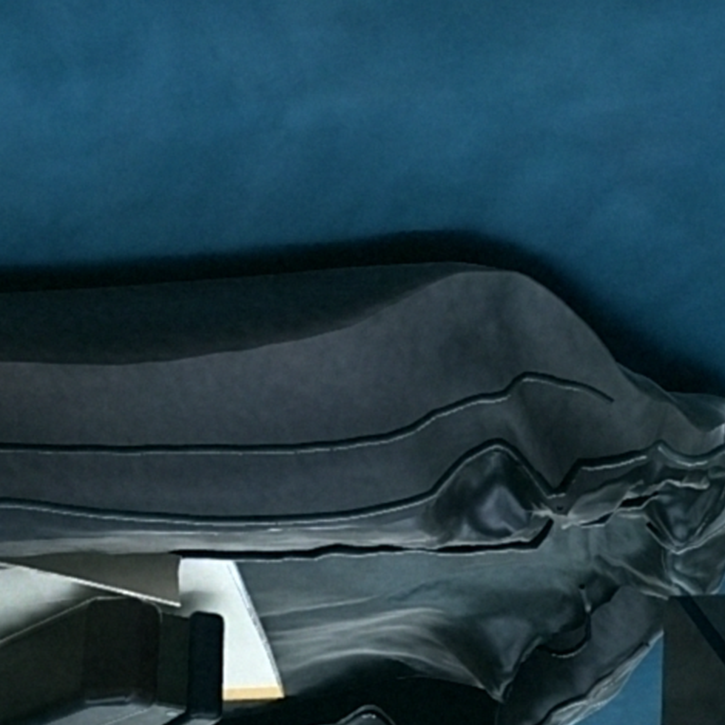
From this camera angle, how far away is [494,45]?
226mm

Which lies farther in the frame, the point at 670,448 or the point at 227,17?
the point at 670,448

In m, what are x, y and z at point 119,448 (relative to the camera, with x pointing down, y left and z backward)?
(0.016, 0.046, -0.260)

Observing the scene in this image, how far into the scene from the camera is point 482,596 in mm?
369

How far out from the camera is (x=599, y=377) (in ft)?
0.90

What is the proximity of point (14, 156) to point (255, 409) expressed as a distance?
63 millimetres

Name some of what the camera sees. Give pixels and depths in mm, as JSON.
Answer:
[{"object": "black bag", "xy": [394, 415], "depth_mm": 261}, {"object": "black stapler", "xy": [90, 667], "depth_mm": 330}]

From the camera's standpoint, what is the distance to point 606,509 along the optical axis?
29.0 cm

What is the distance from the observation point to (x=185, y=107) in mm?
235

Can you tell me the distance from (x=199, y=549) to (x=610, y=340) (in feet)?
0.33

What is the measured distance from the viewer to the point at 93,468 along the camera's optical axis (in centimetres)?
26.3

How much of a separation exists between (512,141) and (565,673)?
17.9cm

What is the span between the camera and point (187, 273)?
274 millimetres

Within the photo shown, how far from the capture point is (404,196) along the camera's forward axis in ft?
0.84

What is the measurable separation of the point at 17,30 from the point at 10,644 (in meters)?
0.19

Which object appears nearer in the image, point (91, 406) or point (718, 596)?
point (718, 596)

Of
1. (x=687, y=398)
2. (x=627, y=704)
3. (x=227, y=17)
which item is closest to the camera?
(x=227, y=17)

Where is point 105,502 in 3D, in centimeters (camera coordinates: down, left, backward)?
(2.7, 4.9, -26.6)
